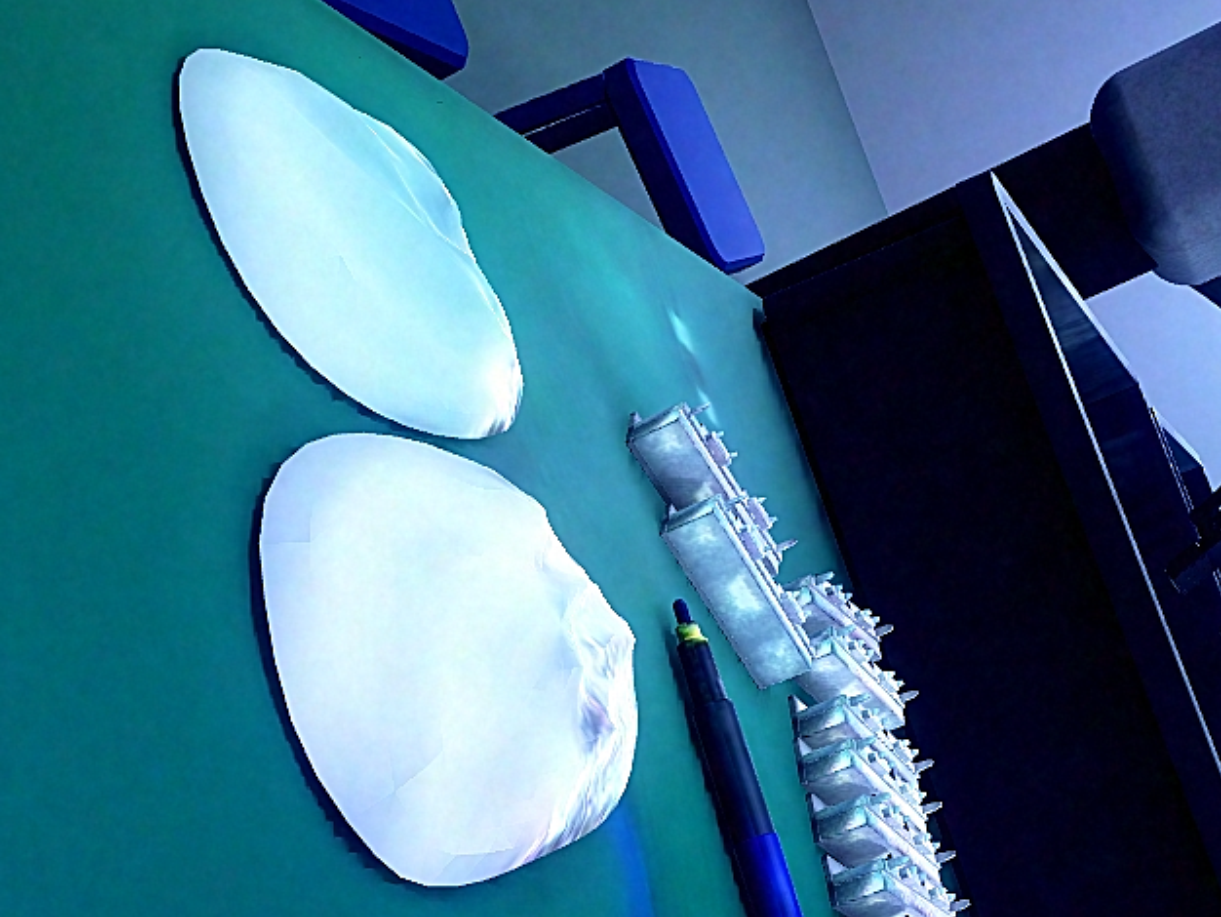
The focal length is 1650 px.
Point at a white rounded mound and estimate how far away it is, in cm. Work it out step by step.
Position in the image: (316, 207)
Edge pixels: (246, 56), (458, 438)
Size in pixels = sqrt((458 - 246)^2 + (438 - 56)^2) = 437 px
Physical size: about 12.7 cm
Depth = focal length * physical size / size in pixels = 1650 * 12.7 / 437 = 48.0 cm
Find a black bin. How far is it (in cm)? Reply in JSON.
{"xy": [1081, 894], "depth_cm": 85.6}
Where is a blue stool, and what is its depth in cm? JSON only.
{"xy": [664, 153], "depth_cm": 206.2}
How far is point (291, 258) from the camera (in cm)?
46.2
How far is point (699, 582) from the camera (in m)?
0.687
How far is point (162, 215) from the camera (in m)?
0.429
